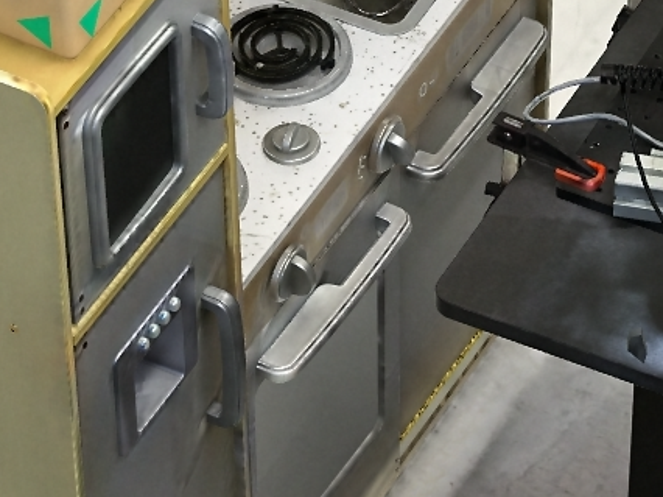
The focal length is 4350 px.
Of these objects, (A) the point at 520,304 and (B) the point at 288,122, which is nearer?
(A) the point at 520,304

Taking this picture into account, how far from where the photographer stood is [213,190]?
375.2cm

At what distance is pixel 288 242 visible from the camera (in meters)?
3.947

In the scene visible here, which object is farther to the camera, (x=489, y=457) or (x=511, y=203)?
(x=489, y=457)

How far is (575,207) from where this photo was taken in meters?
3.731

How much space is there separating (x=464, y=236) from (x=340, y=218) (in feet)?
1.192

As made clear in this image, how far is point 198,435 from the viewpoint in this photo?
3912 mm

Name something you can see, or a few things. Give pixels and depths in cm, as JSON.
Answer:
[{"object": "oven knob", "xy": [296, 282], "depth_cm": 394.7}]

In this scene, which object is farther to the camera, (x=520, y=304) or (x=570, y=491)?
(x=570, y=491)

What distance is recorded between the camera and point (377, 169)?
13.326ft

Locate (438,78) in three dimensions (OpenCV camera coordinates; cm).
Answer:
(10.2, -16.2, 415.7)

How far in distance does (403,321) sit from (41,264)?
2.831 feet

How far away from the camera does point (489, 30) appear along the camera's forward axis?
424.2 cm

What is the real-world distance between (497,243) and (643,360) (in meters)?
0.269

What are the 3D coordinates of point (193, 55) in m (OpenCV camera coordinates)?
(-0.114, -0.160, 3.603)

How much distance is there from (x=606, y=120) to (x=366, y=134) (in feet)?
1.048

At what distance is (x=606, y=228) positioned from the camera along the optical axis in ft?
12.183

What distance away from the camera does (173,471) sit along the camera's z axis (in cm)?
388.6
